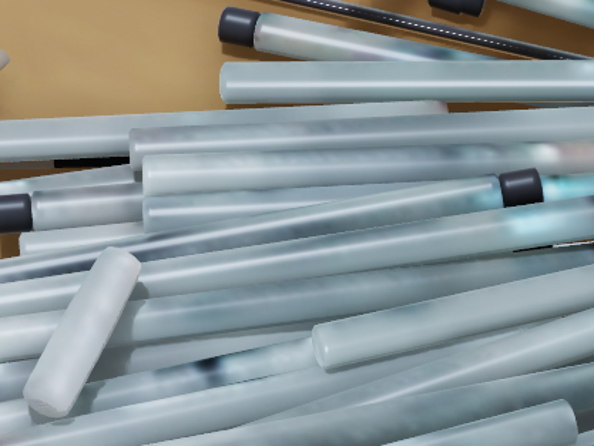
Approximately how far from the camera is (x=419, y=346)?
743 millimetres

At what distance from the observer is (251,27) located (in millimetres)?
818

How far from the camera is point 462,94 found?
79.8 cm

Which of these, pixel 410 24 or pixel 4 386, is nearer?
pixel 4 386

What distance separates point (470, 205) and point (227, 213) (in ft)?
0.175

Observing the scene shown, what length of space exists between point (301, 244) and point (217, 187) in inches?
1.21

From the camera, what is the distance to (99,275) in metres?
0.738

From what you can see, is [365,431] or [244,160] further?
[244,160]

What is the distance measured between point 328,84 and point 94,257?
7.6cm

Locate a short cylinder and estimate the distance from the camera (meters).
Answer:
(84, 311), 0.734 meters

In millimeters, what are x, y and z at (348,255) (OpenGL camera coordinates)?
(11, -7, -752)

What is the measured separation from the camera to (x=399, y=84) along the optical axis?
2.622ft

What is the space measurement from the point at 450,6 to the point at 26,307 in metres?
0.139

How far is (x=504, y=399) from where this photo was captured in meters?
0.727

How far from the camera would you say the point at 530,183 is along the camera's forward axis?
30.04 inches

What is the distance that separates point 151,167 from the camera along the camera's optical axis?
30.42 inches

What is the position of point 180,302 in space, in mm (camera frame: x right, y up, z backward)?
(-25, -17, -747)

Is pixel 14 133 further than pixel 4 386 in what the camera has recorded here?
Yes
